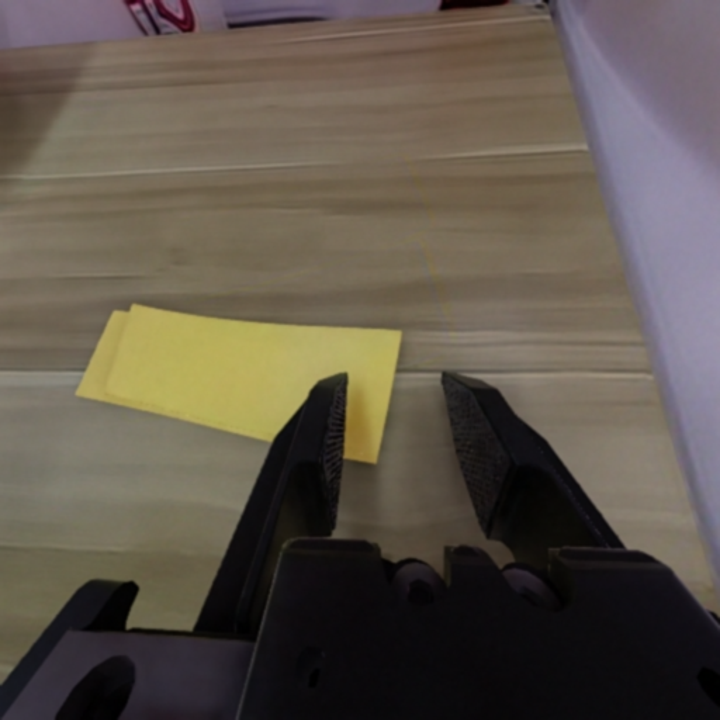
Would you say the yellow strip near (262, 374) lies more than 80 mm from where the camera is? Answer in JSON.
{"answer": true}
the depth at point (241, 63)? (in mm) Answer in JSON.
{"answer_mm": 204}
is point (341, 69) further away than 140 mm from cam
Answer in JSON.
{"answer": true}
